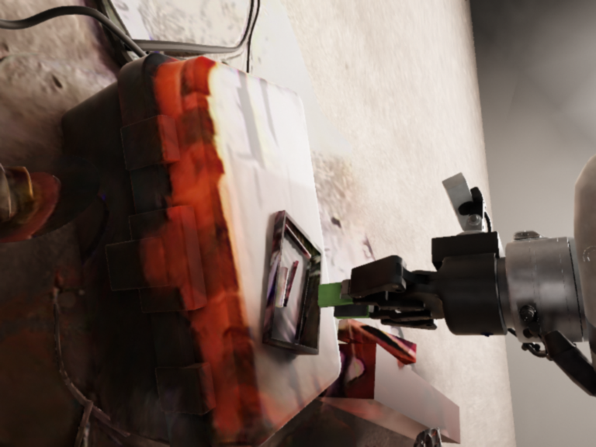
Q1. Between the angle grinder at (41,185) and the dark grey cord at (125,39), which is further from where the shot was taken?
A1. The dark grey cord.

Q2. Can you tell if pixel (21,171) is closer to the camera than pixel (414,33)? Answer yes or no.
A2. Yes.

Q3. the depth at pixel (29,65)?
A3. 49.2 centimeters.

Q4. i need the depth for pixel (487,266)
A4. 40.8 centimeters.

